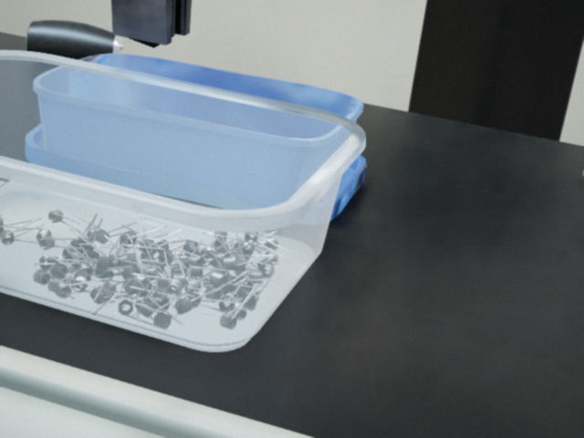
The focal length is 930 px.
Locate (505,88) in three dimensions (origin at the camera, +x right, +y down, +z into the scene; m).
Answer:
(0.235, -0.145, 1.026)

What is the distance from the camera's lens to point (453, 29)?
41.41 inches

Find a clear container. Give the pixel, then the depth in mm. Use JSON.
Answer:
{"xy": [146, 174], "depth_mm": 344}

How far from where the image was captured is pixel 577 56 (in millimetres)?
1059

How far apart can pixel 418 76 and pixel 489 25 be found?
13.7 cm

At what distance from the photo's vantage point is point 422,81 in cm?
111.0

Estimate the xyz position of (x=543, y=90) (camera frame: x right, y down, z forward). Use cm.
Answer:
(28.6, -14.6, 105.5)

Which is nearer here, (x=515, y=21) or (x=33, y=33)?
(x=33, y=33)

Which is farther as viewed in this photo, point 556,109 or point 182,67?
point 556,109

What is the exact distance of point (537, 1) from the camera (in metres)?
1.000

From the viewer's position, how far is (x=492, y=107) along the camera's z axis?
1029mm

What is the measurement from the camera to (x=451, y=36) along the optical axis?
3.463ft

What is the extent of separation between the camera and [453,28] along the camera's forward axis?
3.445 ft

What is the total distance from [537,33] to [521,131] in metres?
0.114

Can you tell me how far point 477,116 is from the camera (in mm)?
1032

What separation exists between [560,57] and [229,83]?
725 mm

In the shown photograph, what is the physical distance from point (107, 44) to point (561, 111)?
0.710m

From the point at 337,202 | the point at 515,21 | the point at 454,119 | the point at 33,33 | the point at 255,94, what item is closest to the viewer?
the point at 337,202
